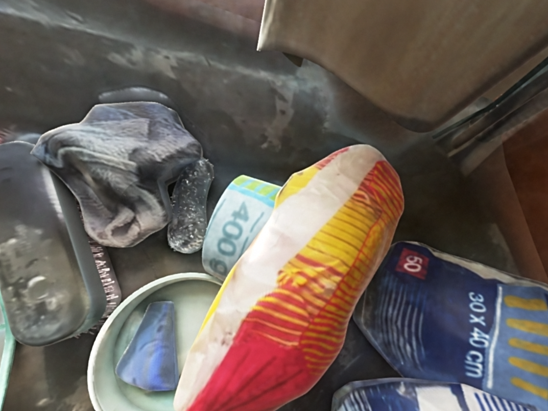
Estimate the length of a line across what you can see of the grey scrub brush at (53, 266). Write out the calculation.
Actual span ~ 17.9 cm
Opposite edges: (21, 141), (72, 336)
Span in the image = sqrt((72 - 21)**2 + (336 - 141)**2) = 202 px
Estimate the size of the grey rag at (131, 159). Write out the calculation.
Actual span ~ 12.5 cm
Opposite edges: (77, 199), (182, 124)
Span in the image = sqrt((182 - 77)**2 + (199 - 124)**2) = 129 px
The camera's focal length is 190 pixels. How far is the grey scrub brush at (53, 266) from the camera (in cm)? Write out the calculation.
Depth = focal length * actual span / span in the image = 190 * 17.9 / 202 = 16.8 cm
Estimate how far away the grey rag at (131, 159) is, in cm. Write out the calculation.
Depth = focal length * actual span / span in the image = 190 * 12.5 / 129 = 18.4 cm
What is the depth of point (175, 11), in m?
0.173
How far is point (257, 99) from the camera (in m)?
0.224
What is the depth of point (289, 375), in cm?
12.8
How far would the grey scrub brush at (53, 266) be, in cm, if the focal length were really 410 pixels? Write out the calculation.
Depth = focal length * actual span / span in the image = 410 * 17.9 / 202 = 36.3 cm
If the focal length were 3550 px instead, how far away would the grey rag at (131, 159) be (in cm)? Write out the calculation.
Depth = focal length * actual span / span in the image = 3550 * 12.5 / 129 = 344.0 cm
